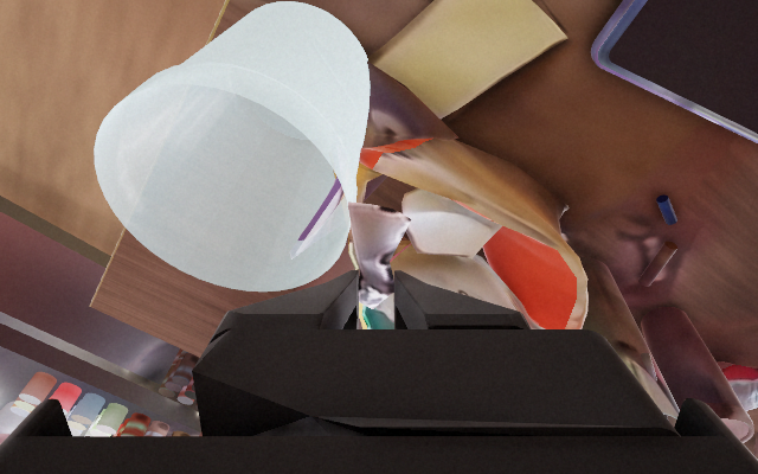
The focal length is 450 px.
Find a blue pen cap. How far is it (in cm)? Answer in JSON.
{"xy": [669, 210], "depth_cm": 33.6}
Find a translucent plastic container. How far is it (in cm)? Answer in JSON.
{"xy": [270, 146], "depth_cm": 33.1}
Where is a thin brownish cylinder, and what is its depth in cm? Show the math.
Position in the image: (667, 251)
Endpoints: (642, 284), (673, 242)
Apparent size = √((673 − 642)² + (284 − 242)²) = 52 px
Actual size ≈ 4.5 cm
Depth = focal length × actual size ÷ apparent size = 450 × 4.5 ÷ 52 = 38.9 cm
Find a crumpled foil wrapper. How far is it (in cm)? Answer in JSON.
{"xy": [371, 247], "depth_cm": 13.5}
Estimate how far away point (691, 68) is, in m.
0.265
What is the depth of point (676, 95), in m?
0.276
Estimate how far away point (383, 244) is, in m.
0.134
